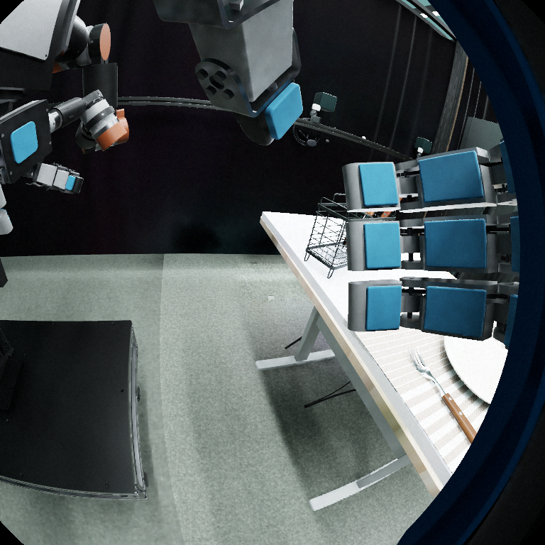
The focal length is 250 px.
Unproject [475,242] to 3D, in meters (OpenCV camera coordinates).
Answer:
(0.089, -0.013, 0.087)

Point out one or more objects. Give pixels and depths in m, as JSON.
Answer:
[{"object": "brown handled fork", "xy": [459, 417], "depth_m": 0.230}, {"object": "black wire utensil holder", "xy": [311, 252], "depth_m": 0.502}]

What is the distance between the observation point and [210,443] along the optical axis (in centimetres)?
75.4

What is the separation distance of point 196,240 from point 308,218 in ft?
3.041

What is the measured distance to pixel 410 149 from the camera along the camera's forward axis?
1.574m

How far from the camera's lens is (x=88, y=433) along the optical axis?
379 mm

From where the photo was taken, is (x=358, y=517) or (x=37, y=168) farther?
(x=358, y=517)

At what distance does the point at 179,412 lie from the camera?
829 mm

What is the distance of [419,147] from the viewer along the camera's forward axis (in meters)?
1.462

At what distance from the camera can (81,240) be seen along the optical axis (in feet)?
4.047

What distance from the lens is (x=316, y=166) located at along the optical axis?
4.835 ft

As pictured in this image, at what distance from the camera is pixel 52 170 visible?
11.13 inches

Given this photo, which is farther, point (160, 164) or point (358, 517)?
point (160, 164)

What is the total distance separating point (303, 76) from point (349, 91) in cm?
31.6

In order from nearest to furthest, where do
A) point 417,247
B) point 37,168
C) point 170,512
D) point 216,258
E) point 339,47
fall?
point 417,247 < point 37,168 < point 170,512 < point 339,47 < point 216,258

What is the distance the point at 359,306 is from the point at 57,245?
5.735ft

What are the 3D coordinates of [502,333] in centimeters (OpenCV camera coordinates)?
(10.7, 2.8, 8.2)

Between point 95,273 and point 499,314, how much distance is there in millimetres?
1818
